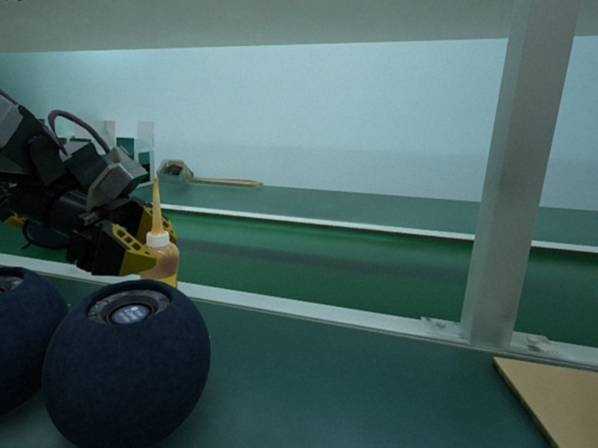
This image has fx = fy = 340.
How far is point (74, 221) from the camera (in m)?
0.41
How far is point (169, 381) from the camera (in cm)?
23.7
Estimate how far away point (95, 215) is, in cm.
40.0
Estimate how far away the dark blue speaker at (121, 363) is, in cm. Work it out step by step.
True span ~ 12.0 cm
Endpoints: (43, 363), (210, 363)
Span in the image = 210 - 43 = 167 px
Depth = focal length * true span / span in the image = 340 * 12.0 / 167 = 24.4 cm
